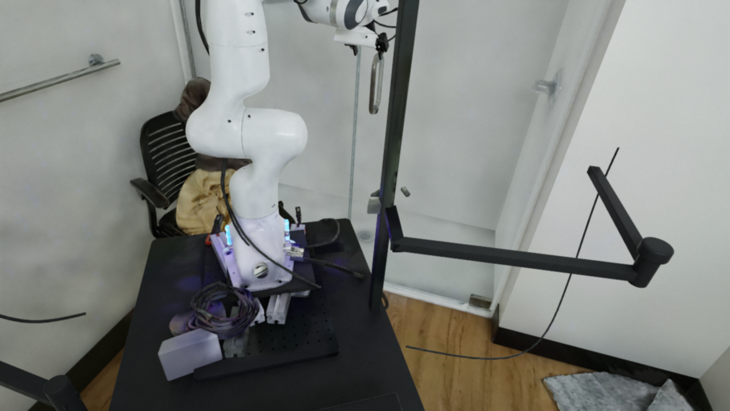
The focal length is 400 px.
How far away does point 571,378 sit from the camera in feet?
5.616

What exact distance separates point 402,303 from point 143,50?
1.562 metres

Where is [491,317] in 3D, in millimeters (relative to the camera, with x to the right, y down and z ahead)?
(624, 549, 1964)

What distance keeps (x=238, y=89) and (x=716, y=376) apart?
199.3cm

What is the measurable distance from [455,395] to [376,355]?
0.922 metres

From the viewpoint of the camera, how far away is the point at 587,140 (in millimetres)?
1266

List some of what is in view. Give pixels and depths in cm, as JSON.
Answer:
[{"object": "coil", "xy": [226, 290], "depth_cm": 90.3}, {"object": "black office chair", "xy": [155, 191], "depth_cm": 139.7}]

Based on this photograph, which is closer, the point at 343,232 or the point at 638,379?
the point at 343,232

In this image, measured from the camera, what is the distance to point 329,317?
3.127 feet

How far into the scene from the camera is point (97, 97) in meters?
1.337

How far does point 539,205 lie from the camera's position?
1.523 m

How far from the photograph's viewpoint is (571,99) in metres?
1.395

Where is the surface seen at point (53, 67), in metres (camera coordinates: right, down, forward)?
(-0.919, -0.409, 1.179)

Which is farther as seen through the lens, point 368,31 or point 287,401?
point 368,31

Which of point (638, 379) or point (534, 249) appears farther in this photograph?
point (638, 379)

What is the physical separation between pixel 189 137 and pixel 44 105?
69.5cm

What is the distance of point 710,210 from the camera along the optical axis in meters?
1.274

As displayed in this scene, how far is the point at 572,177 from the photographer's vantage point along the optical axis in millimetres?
1343
